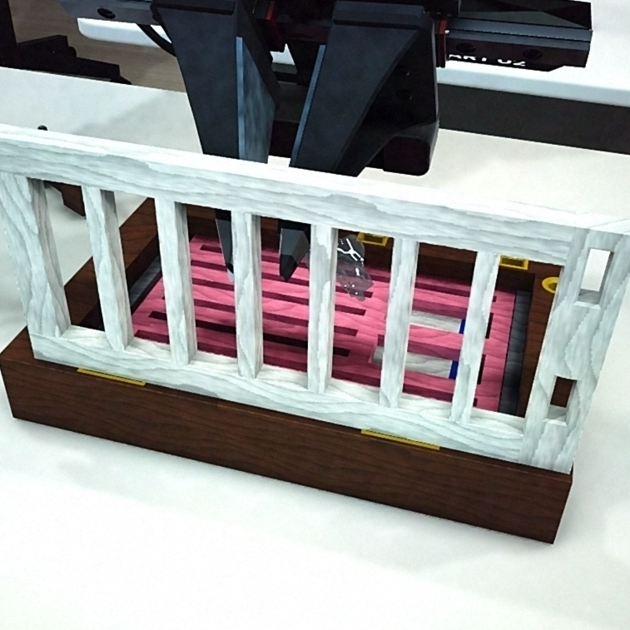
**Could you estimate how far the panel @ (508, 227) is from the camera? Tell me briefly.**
Approximately 20.5 centimeters.

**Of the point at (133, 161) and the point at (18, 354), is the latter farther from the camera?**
yes

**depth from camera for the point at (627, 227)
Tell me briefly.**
Estimated at 19.9 centimeters.

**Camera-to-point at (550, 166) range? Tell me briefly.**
Depth: 48.3 centimeters.

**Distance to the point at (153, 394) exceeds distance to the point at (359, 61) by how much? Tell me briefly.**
Approximately 4.8 centimeters.

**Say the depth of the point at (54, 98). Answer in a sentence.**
It's about 54.8 centimeters away.

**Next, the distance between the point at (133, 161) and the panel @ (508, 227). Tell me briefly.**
Around 10.3 centimeters.

